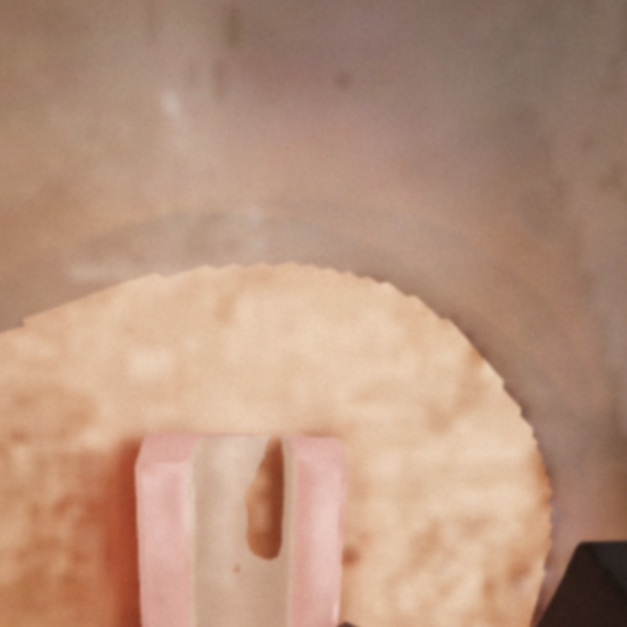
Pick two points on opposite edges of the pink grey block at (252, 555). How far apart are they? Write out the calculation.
Physical span: about 4.5 cm
Opposite edges: (138, 555), (341, 555)
Apparent span = 341 - 138 = 203 px
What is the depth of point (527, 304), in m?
0.133
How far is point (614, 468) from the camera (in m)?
0.151
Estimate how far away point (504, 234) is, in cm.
12.4
